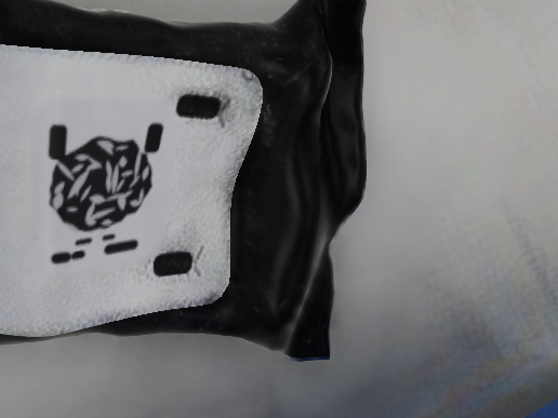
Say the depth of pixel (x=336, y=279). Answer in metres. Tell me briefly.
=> Pixel (x=336, y=279) is at a depth of 0.243 metres.
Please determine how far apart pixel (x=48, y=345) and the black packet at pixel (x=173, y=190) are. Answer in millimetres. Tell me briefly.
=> Pixel (x=48, y=345) and the black packet at pixel (x=173, y=190) sit about 64 millimetres from each other.
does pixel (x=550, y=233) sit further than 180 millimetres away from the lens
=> yes
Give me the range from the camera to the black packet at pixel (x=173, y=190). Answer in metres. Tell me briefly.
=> The black packet at pixel (x=173, y=190) lies at roughly 0.188 metres from the camera.
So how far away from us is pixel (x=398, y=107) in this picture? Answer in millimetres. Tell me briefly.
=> Pixel (x=398, y=107) lies at roughly 246 millimetres from the camera.
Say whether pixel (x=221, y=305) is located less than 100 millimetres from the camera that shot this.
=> no
